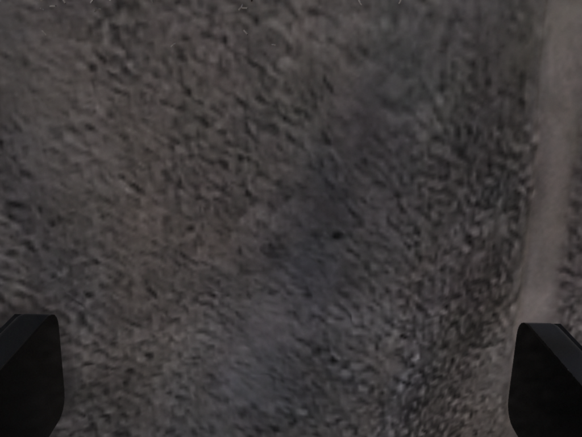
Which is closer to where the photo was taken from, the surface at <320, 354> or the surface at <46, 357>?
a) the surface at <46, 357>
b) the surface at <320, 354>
a
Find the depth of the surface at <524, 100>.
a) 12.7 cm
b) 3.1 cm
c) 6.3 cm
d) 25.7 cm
a
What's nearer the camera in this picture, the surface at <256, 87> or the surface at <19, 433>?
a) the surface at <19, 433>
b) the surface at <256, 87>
a
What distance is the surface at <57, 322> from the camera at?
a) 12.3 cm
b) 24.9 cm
a
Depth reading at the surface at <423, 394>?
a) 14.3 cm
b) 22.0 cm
a
